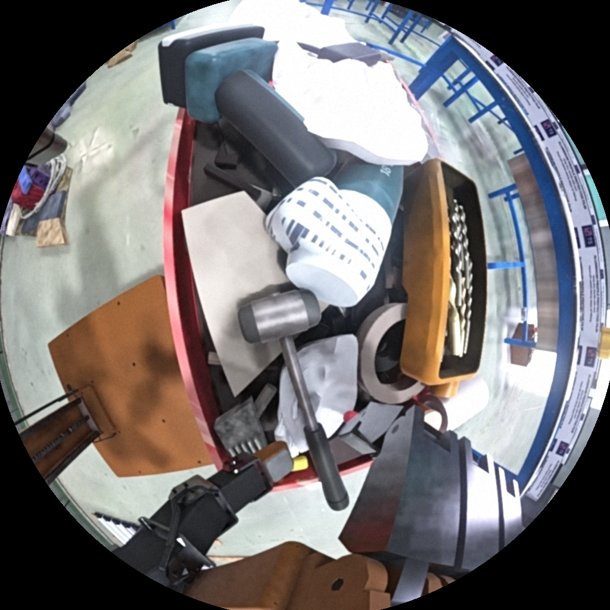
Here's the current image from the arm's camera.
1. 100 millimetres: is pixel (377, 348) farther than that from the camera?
Yep
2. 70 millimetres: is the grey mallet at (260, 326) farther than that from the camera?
Yep
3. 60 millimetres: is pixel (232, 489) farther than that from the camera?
Yep
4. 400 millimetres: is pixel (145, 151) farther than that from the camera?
Yep
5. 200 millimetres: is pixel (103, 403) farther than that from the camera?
Yep
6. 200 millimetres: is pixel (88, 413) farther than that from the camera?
Yep
